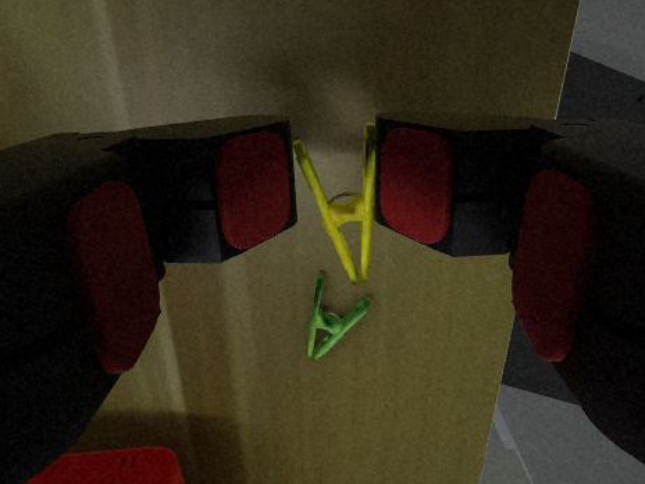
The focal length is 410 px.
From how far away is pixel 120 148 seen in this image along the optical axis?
102mm

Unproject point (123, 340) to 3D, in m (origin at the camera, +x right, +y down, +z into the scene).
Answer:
(-0.037, 0.018, 0.078)

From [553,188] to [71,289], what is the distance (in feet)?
0.28

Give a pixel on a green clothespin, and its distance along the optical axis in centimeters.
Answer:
(325, 321), 26.2 centimeters

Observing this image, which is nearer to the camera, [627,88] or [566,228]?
[566,228]

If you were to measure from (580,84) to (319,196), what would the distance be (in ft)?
1.74

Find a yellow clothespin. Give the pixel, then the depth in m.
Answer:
[352,210], 0.162 m

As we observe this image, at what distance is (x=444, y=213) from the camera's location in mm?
119

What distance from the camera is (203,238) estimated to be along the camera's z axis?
0.407 feet

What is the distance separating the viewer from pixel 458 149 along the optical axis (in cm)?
11.2

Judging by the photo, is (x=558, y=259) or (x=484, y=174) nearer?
(x=558, y=259)

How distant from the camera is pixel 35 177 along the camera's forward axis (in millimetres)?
73

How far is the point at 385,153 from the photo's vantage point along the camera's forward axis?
0.14m

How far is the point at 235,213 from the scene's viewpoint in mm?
124

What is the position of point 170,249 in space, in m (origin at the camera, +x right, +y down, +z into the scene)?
(-0.046, 0.002, 0.127)

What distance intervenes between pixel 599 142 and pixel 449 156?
0.04m

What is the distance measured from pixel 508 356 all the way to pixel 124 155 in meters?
0.74

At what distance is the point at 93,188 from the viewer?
7.6cm

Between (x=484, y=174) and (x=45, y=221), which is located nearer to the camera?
(x=45, y=221)
